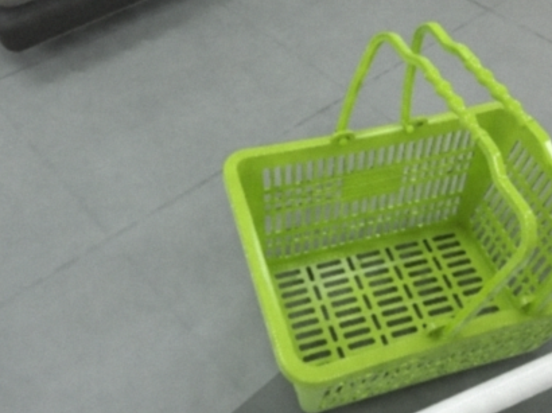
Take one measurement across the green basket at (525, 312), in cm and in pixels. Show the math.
True span ≈ 32.7 cm
Edge pixels: (352, 80), (488, 363)
Apparent span = √((488 - 352)² + (363 - 80)²) = 314 px
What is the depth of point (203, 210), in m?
0.78
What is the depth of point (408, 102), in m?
0.60
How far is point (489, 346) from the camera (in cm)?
57.2
